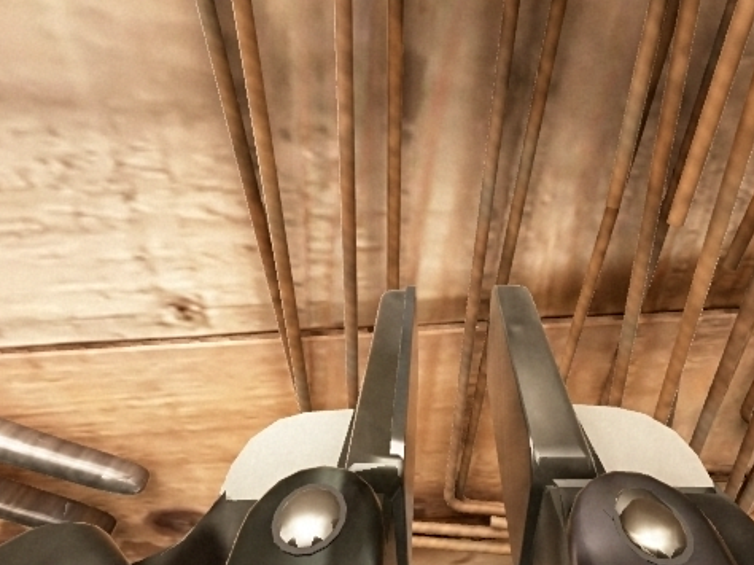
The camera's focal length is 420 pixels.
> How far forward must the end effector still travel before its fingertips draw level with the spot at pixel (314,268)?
Roughly 4.7 centimetres.
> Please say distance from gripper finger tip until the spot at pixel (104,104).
Roughly 10.1 centimetres.
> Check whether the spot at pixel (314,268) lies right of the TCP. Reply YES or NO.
NO.
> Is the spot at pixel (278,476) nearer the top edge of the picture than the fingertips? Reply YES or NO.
NO.
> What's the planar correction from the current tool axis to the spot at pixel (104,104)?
Left 8.3 centimetres / up 3.6 centimetres.
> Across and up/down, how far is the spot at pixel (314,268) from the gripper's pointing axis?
Left 3.9 centimetres / down 1.0 centimetres.
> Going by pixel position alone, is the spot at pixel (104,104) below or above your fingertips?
Above.
